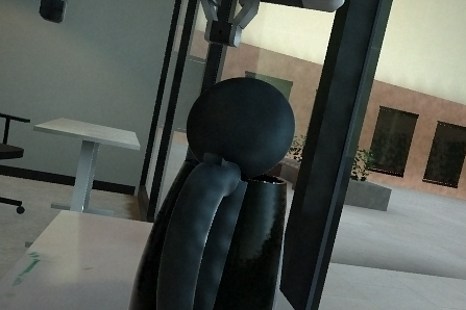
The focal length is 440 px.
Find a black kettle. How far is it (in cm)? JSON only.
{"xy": [209, 277], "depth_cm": 39.9}
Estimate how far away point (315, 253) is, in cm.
81.4
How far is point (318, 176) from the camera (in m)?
0.791
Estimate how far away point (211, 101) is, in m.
0.446
